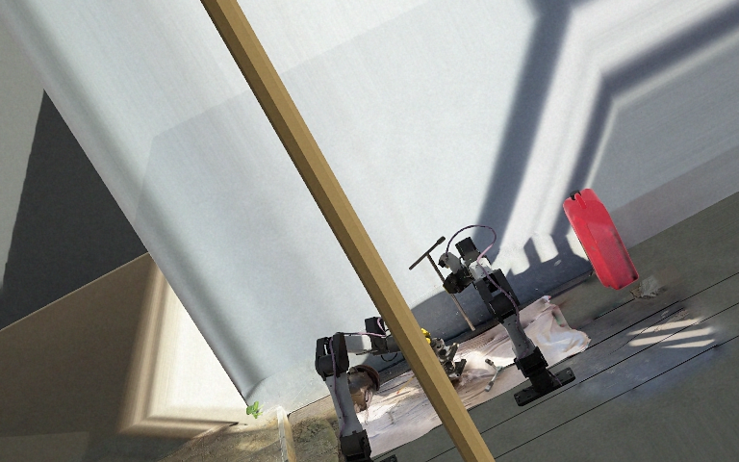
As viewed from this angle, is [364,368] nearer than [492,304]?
No

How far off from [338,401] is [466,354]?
621 mm

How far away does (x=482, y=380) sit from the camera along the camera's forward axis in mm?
4026

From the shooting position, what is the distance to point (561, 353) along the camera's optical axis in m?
3.943

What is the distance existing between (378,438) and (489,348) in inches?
19.70

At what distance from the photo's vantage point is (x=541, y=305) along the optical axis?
4.278 metres

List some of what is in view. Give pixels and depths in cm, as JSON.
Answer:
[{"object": "red plastic jerry can", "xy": [614, 275], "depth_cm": 410.2}]

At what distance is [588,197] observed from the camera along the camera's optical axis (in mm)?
4100

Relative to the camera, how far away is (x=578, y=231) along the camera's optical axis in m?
4.111

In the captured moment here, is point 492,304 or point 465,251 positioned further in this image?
point 465,251

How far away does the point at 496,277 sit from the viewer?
360.7 centimetres

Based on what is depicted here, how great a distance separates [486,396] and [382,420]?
15.79 inches

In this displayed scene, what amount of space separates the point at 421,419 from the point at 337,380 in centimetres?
36.4

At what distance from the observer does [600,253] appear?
4.077 metres

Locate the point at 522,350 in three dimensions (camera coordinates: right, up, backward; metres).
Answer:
(0.467, -0.367, -3.728)

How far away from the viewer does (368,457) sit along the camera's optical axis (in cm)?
380.7

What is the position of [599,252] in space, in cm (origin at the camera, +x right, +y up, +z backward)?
(77.3, -7.3, -407.7)

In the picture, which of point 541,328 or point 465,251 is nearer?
point 465,251
